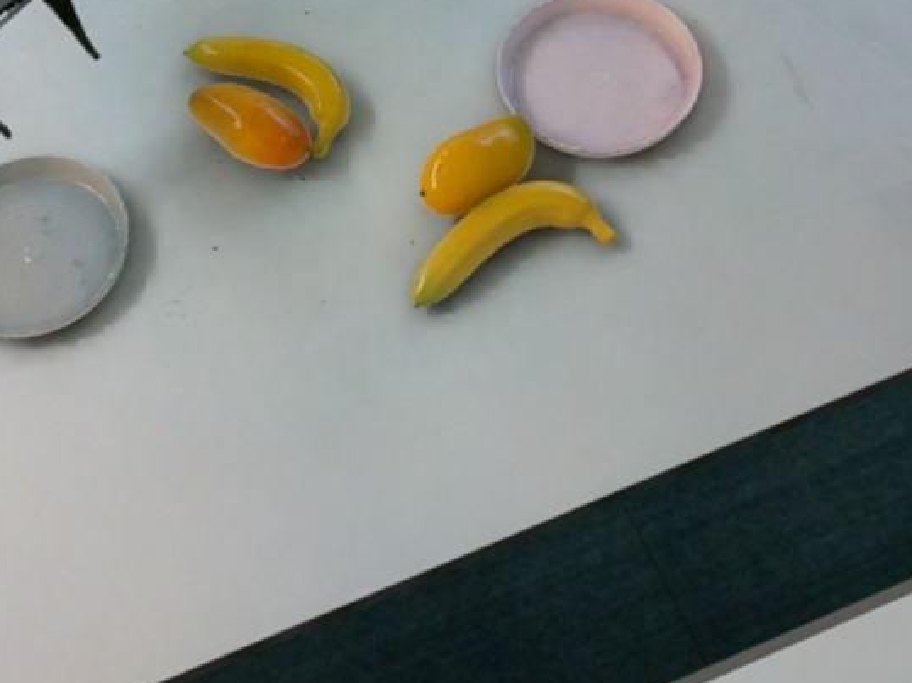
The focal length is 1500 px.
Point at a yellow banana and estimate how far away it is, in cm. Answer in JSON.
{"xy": [444, 260], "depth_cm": 125.9}
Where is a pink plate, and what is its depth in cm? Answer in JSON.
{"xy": [628, 70], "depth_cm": 137.9}
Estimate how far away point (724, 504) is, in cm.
190.8
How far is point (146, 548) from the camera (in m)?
1.19
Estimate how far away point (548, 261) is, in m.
1.28
